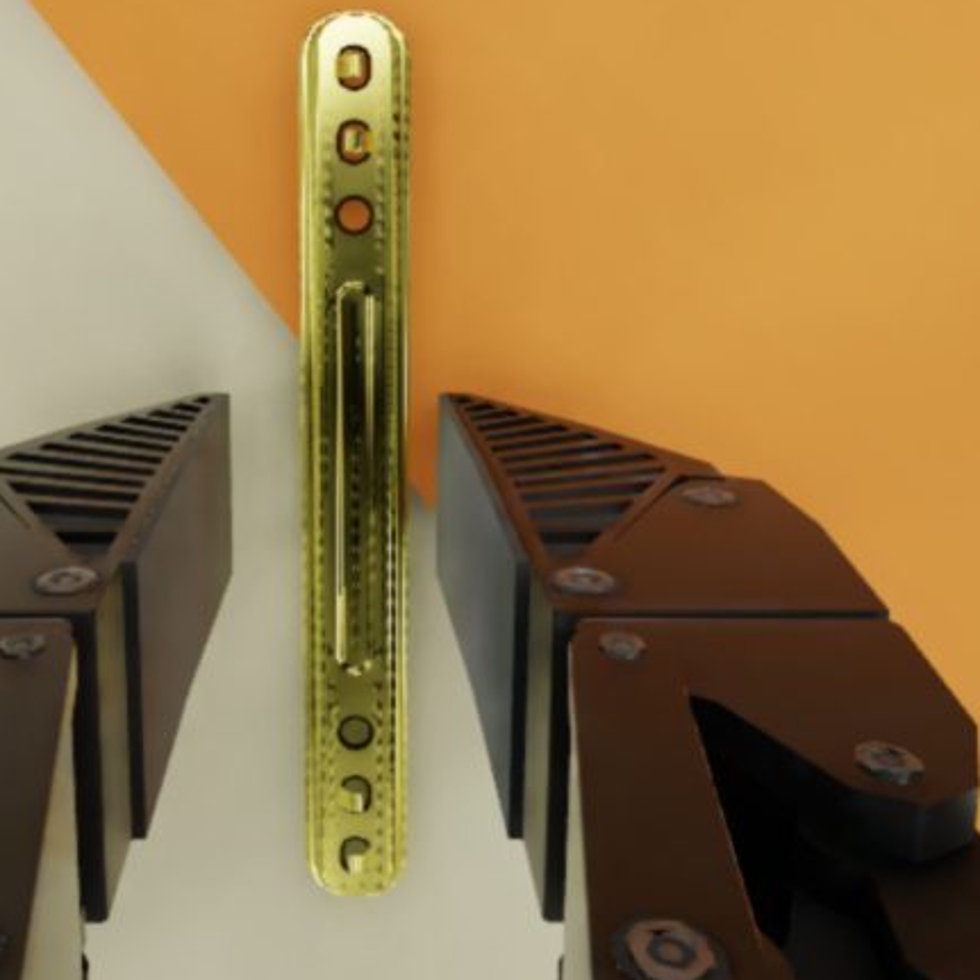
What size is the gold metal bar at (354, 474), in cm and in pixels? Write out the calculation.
Physical size ~ 13.6 cm
Endpoints: (354, 11), (354, 895)
Size in the image = 895 - 11 = 884 px
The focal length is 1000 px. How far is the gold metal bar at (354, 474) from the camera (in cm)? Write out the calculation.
Depth = focal length * physical size / size in the image = 1000 * 13.6 / 884 = 15.4 cm
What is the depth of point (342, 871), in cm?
16.1
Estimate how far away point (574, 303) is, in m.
0.152
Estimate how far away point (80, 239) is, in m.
0.152
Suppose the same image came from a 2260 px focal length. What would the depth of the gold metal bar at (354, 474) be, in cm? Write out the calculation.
Depth = focal length * physical size / size in the image = 2260 * 13.6 / 884 = 34.8 cm
